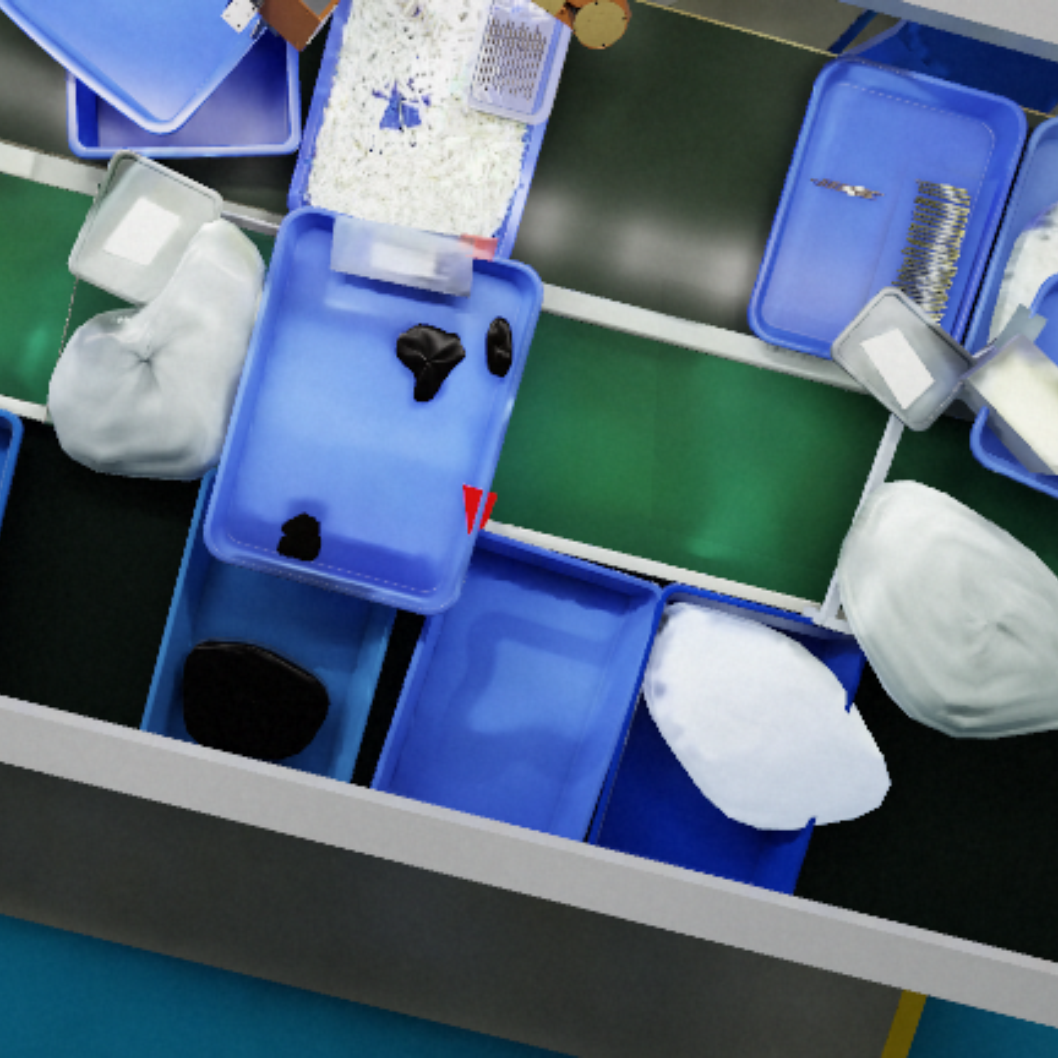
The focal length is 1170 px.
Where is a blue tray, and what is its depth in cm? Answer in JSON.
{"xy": [400, 483], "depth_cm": 158.4}
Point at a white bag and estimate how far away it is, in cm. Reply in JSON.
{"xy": [990, 628], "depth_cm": 150.9}
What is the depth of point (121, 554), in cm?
167.6
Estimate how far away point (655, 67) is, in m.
1.600
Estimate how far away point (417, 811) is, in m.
0.962
